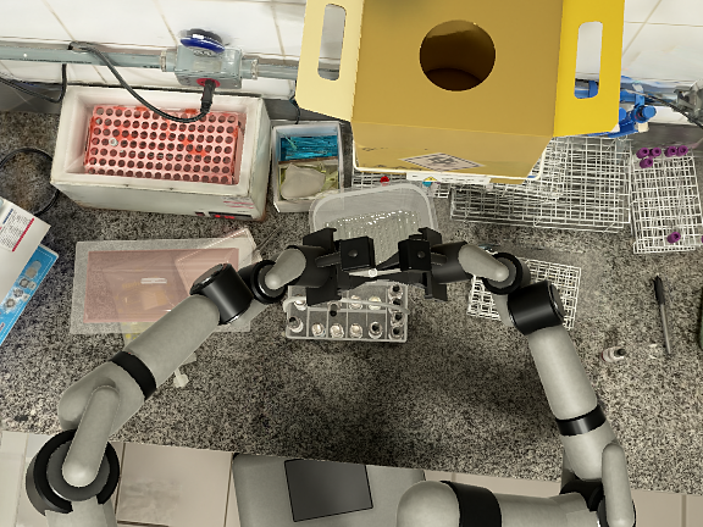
The distance between the lens and the grey box seen at (697, 104) is 118 cm.
The z-distance from the camera to the white water bath seen at (71, 173) is 132 cm.
The camera sees the surface at (361, 64) at a depth of 92 cm.
The surface at (272, 470) is more remote from the camera than the surface at (518, 247) by 58 cm.
The picture puts the surface at (34, 276) at a depth of 139 cm.
The estimated depth of the surface at (131, 517) from the camera is 222 cm.
